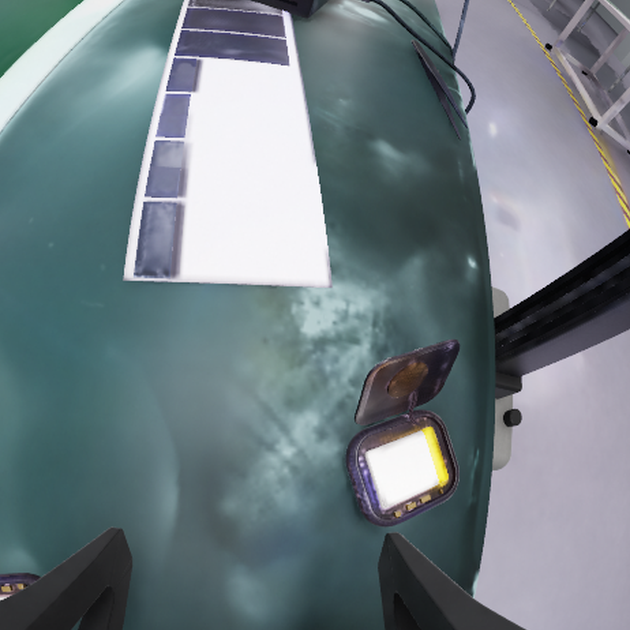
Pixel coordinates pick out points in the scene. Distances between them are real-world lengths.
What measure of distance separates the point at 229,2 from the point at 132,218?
0.248 m

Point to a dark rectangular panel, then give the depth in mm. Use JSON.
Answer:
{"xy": [162, 157], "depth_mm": 186}

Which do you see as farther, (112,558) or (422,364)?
(422,364)

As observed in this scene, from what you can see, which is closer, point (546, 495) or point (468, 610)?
point (468, 610)

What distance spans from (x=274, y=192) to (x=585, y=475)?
1468 mm

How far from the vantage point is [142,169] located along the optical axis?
18.0 cm

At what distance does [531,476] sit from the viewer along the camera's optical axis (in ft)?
3.434

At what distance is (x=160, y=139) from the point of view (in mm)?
191

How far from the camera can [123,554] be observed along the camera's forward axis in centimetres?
7.8

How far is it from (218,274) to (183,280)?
0.016 m

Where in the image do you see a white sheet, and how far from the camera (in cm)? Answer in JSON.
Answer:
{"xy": [261, 164], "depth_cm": 20.2}

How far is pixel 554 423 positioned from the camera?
45.02 inches

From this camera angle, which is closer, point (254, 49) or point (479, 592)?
point (254, 49)

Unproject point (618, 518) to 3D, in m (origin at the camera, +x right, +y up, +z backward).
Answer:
(1.172, -0.756, -1.093)

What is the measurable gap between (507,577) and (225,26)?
1338 mm

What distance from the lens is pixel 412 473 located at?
0.154 metres

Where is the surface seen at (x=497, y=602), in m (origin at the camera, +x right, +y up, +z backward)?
(0.544, -0.810, -0.871)

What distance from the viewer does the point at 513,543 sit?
3.120 feet

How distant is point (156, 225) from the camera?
0.170 metres

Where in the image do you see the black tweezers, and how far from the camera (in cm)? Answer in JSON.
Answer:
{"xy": [430, 68], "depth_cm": 28.8}
